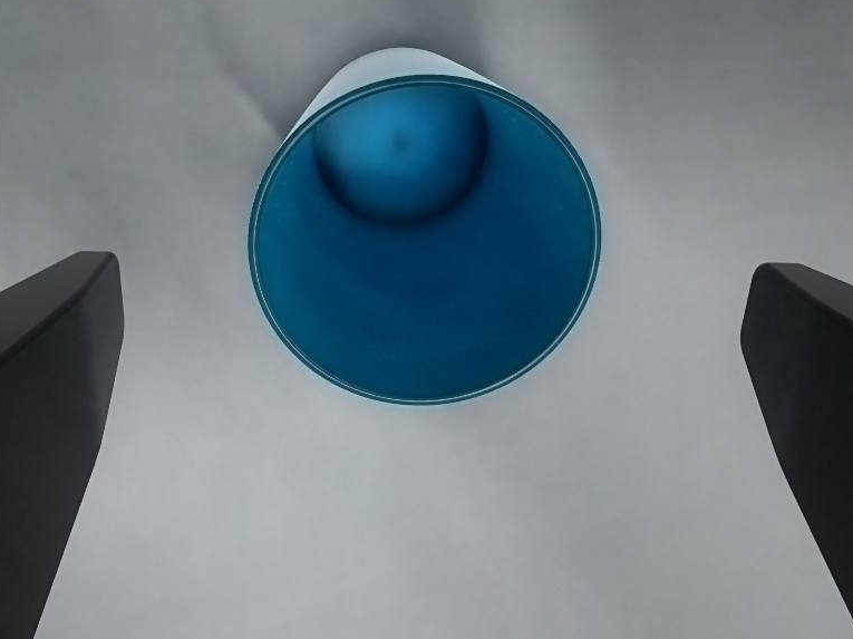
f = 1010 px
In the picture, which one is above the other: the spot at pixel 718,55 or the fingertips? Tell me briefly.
In the picture, the spot at pixel 718,55 is above the fingertips.
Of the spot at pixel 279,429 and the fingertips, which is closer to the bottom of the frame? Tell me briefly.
The spot at pixel 279,429 is nearer the bottom of the frame than the fingertips.
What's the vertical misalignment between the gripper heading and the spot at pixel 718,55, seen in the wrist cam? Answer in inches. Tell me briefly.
The spot at pixel 718,55 is 0.4 inches up.
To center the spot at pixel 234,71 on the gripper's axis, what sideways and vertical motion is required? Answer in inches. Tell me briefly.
About 1.1 inches left and 0.3 inches up.
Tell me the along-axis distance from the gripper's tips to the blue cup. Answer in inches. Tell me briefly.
The blue cup is 2.0 inches ahead.
